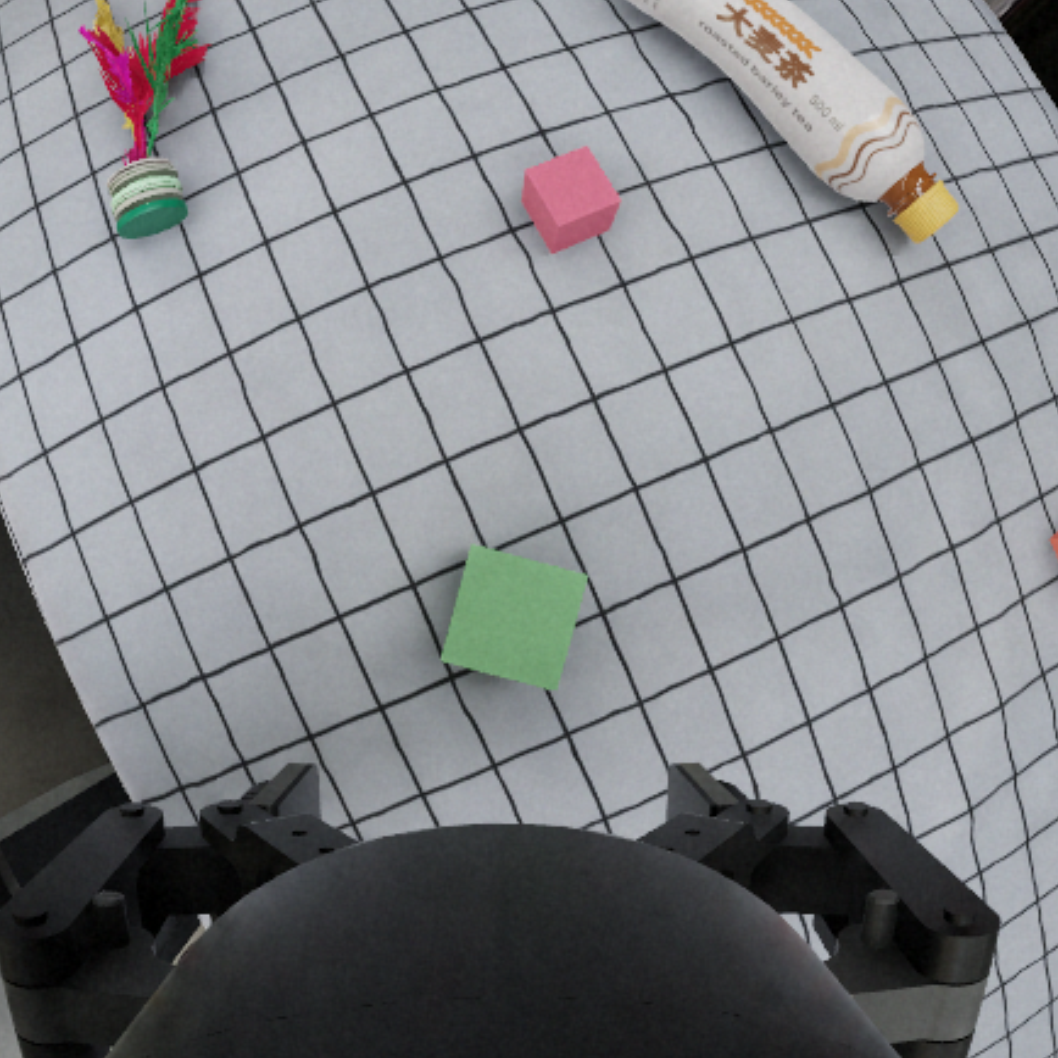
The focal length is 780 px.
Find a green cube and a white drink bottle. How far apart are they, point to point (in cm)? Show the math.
Green cube: pixel (498, 608), depth ≈ 31.5 cm
White drink bottle: pixel (834, 125), depth ≈ 31.1 cm
Offset in the image plane ≈ 28.5 cm
Depth offset = 31.5 − 31.1 = 0.4 cm
Total distance = √(offset in the image plane² + depth offset²) = √(28.5² + 0.4²) = 28.5 cm
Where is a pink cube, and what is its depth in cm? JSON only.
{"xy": [571, 218], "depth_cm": 32.8}
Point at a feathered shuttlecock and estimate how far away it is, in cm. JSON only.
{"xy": [135, 191], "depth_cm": 32.1}
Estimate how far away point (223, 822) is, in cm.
13.1
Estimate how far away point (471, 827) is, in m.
0.06
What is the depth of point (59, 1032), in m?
0.08
